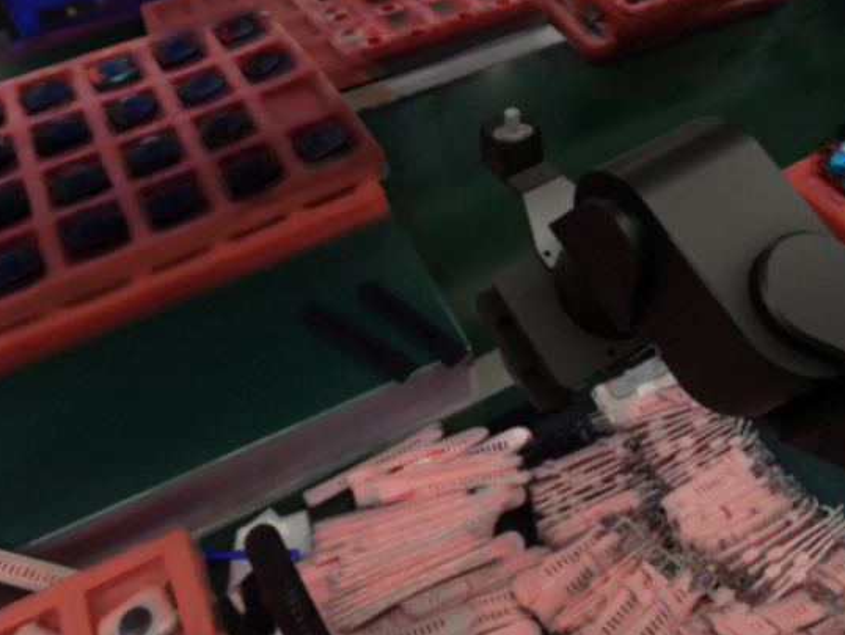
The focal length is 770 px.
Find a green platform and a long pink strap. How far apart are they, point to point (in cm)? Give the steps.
Green platform: pixel (179, 447), depth ≈ 56.8 cm
Long pink strap: pixel (332, 486), depth ≈ 61.5 cm
Difference across the image ≈ 11.2 cm
Depth difference = 61.5 - 56.8 = 4.7 cm
Straight-line distance = √(difference across the image² + depth difference²) = √(11.2² + 4.7²) = 12.1 cm
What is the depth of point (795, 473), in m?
0.620
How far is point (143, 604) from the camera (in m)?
0.512
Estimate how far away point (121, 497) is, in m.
0.542
